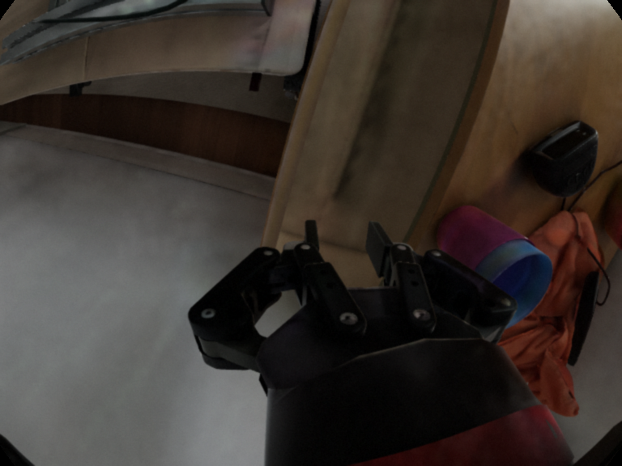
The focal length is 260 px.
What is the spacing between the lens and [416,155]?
417 mm

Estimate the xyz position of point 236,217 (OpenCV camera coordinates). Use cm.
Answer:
(-20.0, -4.2, 67.5)

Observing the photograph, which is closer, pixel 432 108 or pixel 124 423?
pixel 124 423

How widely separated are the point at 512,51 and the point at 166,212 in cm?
71.1

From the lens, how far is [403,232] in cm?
49.1

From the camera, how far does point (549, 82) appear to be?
0.150m

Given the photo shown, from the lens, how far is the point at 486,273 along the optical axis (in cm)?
14.3

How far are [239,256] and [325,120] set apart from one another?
0.322m

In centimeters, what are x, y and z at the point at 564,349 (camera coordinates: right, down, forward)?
(35.9, 16.4, 21.4)

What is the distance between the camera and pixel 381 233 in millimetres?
153

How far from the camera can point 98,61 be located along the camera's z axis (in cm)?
16.9

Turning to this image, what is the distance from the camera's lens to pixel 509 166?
0.199 m

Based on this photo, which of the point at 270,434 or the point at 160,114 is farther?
the point at 160,114

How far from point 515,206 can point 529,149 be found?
65 millimetres

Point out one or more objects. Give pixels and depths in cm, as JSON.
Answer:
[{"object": "magenta cup", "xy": [471, 240], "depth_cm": 17.2}]

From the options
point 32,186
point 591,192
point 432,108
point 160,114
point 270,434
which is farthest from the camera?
point 160,114

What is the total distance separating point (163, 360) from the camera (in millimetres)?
276

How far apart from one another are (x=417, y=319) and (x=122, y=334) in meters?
0.379
